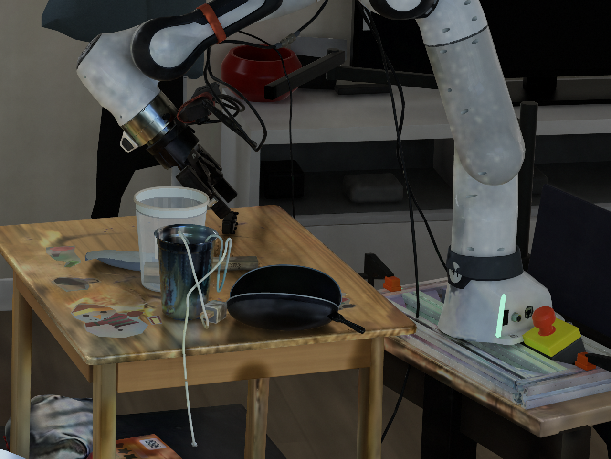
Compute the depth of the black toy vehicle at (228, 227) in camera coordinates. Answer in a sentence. The depth is 4.02 meters.
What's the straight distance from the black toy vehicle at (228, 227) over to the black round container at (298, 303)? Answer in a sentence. It's about 0.47 meters.
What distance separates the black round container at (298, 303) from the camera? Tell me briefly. Approximately 3.58 meters.
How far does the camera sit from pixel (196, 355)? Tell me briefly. Roughly 3.59 meters from the viewpoint.
